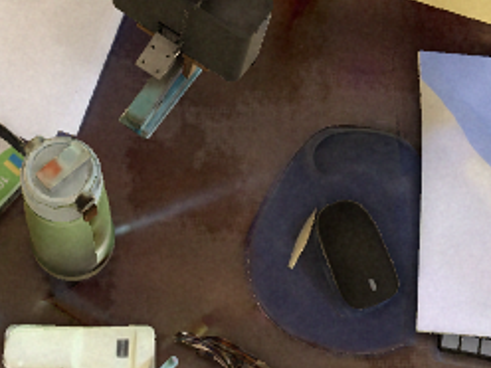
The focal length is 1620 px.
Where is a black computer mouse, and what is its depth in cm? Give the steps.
Pixel: (359, 274)
Edge pixels: (335, 201), (376, 304)
Apparent span = √((376 − 335)² + (304 − 201)²) = 111 px
Physical span ≈ 10.8 cm
Depth = focal length × physical span ÷ apparent span = 1620 × 10.8 ÷ 111 = 157.6 cm
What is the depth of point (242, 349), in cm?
156.5
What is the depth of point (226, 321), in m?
1.59
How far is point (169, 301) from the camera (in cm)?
159.8
